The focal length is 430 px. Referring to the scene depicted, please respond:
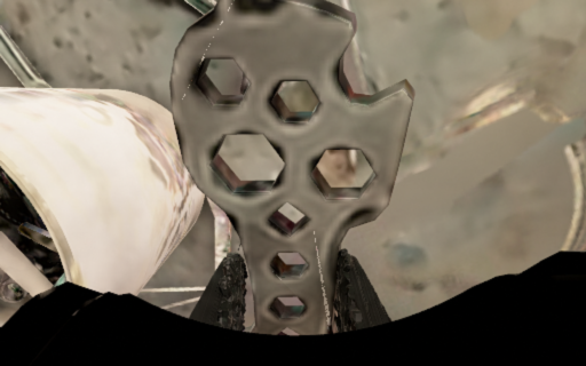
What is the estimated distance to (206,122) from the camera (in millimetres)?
91

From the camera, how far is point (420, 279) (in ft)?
0.92

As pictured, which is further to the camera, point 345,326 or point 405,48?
point 405,48

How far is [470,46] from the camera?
0.802 feet

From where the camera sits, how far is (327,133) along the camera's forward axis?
93mm

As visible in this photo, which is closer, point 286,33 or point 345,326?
point 286,33

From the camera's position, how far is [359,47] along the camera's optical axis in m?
0.25

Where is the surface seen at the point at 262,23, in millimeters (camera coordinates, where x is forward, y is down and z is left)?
(80, -30, 6)

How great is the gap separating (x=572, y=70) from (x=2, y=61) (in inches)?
13.28

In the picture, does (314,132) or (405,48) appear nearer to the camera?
(314,132)

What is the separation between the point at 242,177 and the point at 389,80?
0.11 meters

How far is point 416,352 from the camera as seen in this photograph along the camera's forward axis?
1.7 centimetres

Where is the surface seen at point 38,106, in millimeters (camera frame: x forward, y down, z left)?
(155, -27, 92)

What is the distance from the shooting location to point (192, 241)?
284 mm

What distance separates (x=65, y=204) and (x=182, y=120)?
6.2cm

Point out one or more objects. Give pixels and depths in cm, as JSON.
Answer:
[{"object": "bone wrench", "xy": [310, 29], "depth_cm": 8.0}]

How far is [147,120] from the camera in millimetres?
220

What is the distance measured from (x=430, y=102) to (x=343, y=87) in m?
0.18
